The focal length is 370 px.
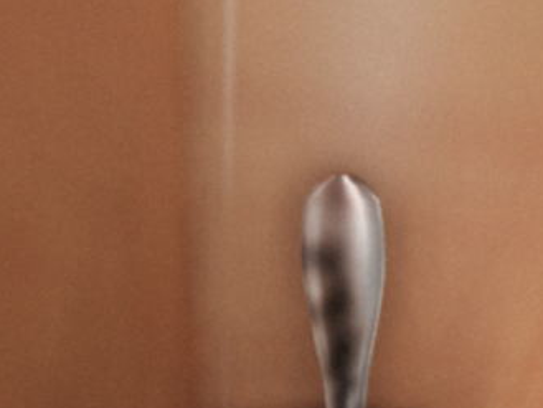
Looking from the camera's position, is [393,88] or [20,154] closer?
[20,154]

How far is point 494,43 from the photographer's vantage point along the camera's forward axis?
63 mm

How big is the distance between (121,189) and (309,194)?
0.101 feet

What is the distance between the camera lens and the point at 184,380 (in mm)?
89

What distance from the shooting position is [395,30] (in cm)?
6.6

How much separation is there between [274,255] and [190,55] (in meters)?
0.042

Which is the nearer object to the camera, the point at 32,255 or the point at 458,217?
the point at 32,255

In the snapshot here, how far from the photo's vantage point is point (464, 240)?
0.243 ft

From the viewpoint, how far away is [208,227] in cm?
8.4

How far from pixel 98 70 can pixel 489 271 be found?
79 millimetres

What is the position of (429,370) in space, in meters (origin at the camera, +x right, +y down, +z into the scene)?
(0.041, 0.043, 0.086)

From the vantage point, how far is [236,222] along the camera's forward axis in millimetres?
84

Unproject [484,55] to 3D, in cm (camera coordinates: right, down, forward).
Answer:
(3.9, -2.7, 6.4)

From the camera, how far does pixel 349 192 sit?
0.225 ft

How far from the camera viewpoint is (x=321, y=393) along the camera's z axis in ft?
0.310

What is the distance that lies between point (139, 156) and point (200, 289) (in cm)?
3.6

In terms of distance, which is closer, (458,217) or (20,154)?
(20,154)
